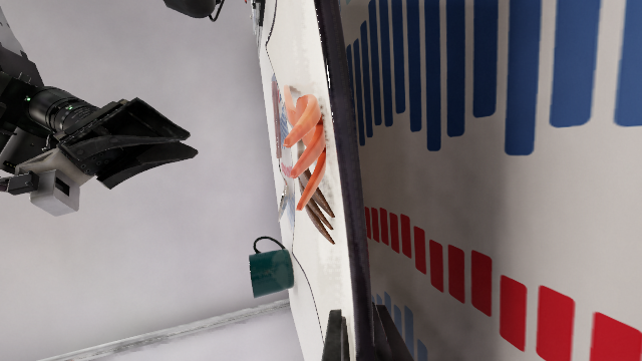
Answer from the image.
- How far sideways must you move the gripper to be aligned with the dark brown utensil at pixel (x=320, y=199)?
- Left: 11 millimeters.
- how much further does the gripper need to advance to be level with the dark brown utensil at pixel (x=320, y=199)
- 19 millimeters.
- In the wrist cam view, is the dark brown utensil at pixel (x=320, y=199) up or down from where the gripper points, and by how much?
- Up: 44 millimeters.
